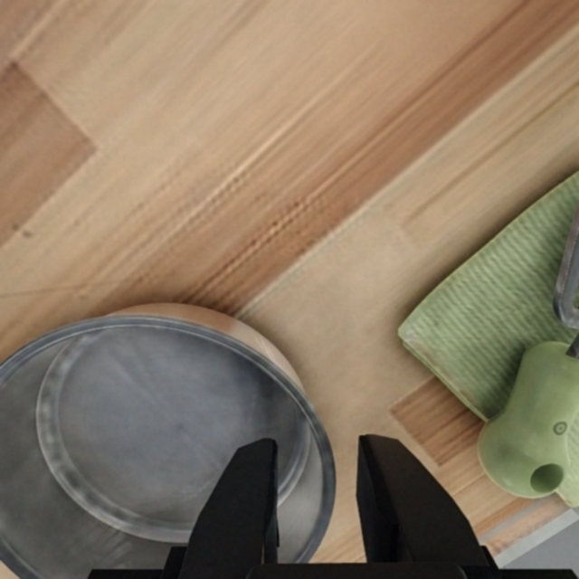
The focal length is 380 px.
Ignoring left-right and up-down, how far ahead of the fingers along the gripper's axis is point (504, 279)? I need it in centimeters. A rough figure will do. Roughly 1 cm.
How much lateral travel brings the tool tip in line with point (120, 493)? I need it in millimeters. Left 68 mm.
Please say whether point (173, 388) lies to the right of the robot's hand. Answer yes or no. No.
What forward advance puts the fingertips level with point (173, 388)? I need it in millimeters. Roughly 13 mm.
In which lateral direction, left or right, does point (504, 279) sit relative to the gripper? Right.
